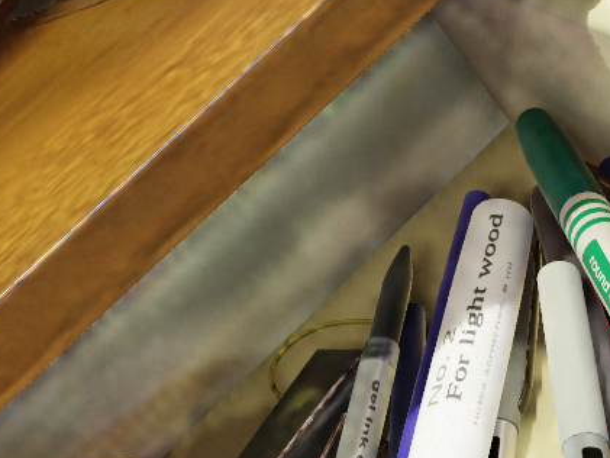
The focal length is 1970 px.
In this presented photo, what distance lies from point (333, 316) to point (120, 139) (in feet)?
0.472

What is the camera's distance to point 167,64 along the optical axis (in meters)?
0.400

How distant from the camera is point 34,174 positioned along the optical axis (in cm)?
40.0

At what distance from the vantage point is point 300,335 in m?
0.518

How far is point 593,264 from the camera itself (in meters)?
0.426

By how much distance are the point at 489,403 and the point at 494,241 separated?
0.046 metres

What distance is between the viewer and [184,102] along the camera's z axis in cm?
38.3

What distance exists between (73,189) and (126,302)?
0.392 ft

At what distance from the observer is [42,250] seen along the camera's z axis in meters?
0.374

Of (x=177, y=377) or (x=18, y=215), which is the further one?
(x=177, y=377)

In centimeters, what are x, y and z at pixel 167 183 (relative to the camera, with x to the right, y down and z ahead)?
(-2.6, -0.9, 37.8)

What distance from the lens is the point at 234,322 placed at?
51.6 cm

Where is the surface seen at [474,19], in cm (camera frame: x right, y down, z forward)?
(4.2, -5.1, 48.3)

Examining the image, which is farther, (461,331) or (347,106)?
(347,106)

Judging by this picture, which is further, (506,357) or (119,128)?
(506,357)

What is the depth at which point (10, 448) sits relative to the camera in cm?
50.0

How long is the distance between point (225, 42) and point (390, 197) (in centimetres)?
14.2
